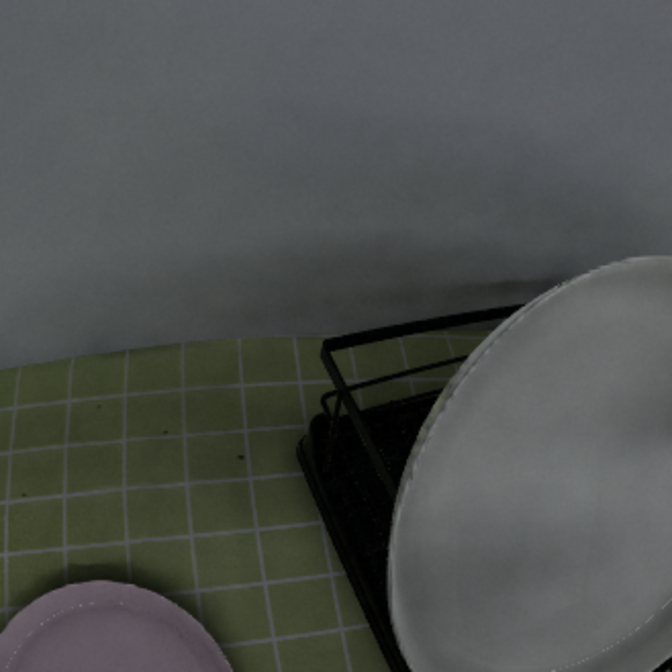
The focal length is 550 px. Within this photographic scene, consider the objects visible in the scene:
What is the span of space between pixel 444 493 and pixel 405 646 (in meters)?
0.05

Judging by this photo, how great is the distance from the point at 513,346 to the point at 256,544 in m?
0.27

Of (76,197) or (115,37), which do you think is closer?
(115,37)

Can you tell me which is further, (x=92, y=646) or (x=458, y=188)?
(x=458, y=188)

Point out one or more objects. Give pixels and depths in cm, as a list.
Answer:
- white plate (615, 487): 17.6 cm
- black dish rack (378, 458): 28.2 cm

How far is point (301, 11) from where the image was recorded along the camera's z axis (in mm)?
256

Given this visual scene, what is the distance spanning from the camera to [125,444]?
394mm

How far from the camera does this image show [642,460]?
0.18m

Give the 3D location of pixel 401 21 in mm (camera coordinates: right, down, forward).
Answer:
(27, -172, 268)

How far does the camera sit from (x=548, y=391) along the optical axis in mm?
161

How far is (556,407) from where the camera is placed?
0.16 meters

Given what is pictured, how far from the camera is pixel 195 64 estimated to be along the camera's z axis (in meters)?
0.27

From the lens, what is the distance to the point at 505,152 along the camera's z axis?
0.35 metres

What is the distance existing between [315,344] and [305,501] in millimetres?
143

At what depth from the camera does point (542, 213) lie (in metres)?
0.40

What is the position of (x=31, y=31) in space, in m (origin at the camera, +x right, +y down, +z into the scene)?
(-0.151, -0.162, 0.226)

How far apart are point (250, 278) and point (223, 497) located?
0.526ft

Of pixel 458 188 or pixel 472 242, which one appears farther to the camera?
pixel 472 242
